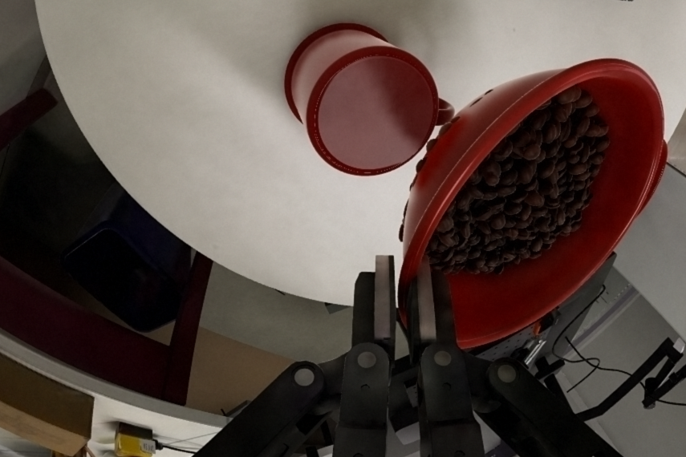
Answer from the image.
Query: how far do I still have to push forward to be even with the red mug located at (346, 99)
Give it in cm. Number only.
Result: 8.6
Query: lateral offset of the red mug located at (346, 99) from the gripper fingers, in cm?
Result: left: 2.7
